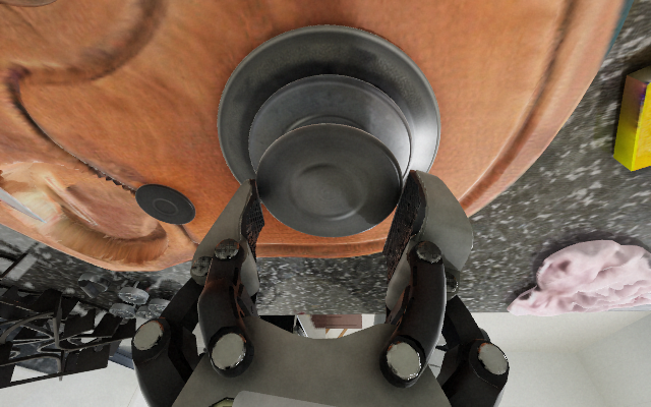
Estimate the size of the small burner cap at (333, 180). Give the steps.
Actual span ~ 7.2 cm
Opposite edges: (256, 180), (402, 180)
Apparent span = 402 - 256 = 146 px
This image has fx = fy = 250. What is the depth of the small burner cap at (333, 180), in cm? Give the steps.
Distance = focal length * actual span / apparent span = 250 * 7.2 / 146 = 12.3 cm
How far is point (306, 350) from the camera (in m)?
0.066
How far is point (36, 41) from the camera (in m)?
0.125
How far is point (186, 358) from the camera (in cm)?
7.4
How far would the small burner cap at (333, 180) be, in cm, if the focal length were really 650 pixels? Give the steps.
Distance = focal length * actual span / apparent span = 650 * 7.2 / 146 = 32.1 cm
